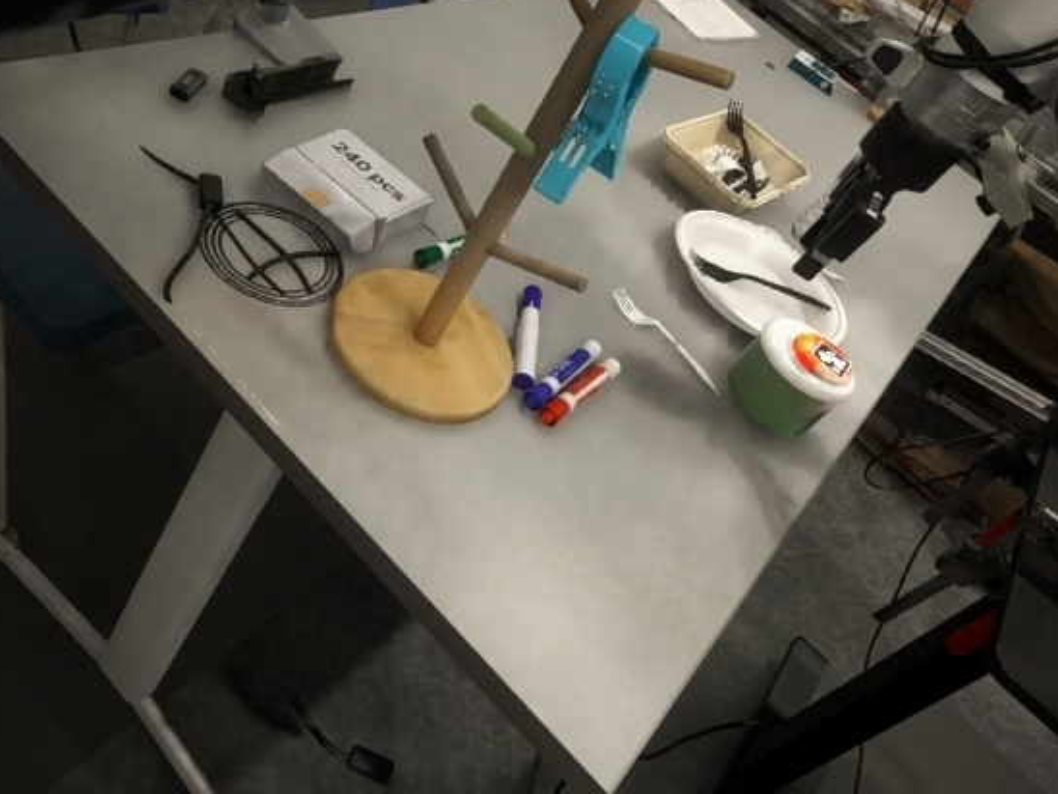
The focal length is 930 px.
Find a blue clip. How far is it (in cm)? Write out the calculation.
Position in the image: (630, 35)
Opposite edges: (564, 200), (654, 28)
Span in the image = sqrt((654 - 564)**2 + (200 - 28)**2) = 194 px
Actual span ~ 11.8 cm
Depth = focal length * actual span / span in the image = 930 * 11.8 / 194 = 56.6 cm
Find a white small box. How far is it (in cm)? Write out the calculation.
Position in the image: (352, 169)
Opposite edges: (300, 144), (404, 233)
Span in the image = sqrt((404 - 300)**2 + (233 - 144)**2) = 137 px
Actual span ~ 12.6 cm
Depth = focal length * actual span / span in the image = 930 * 12.6 / 137 = 85.5 cm
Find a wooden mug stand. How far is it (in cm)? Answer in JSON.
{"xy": [408, 337], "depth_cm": 77.2}
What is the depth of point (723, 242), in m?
1.13
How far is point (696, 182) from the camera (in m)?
1.17
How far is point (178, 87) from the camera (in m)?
0.88
